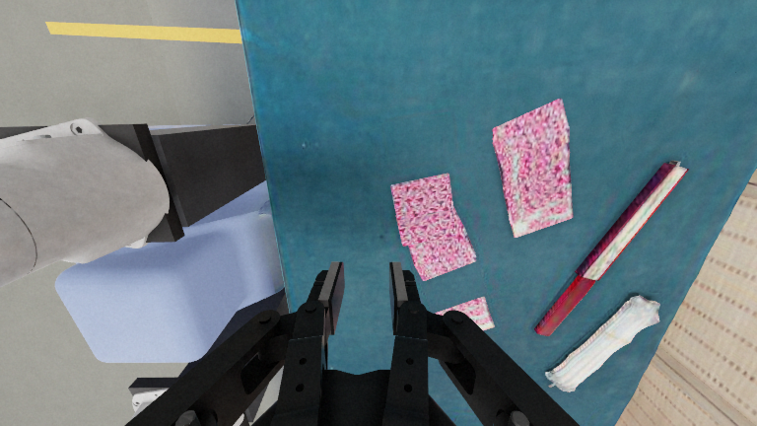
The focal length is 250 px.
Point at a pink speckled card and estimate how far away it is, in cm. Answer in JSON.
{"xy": [404, 201], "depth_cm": 37.9}
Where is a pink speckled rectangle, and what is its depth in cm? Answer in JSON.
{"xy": [518, 152], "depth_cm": 35.1}
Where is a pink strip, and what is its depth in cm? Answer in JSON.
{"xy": [458, 254], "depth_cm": 41.3}
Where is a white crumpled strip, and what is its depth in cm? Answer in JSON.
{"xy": [613, 328], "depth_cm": 44.8}
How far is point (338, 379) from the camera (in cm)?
8.6
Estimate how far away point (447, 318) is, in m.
0.11
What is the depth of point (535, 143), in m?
0.35
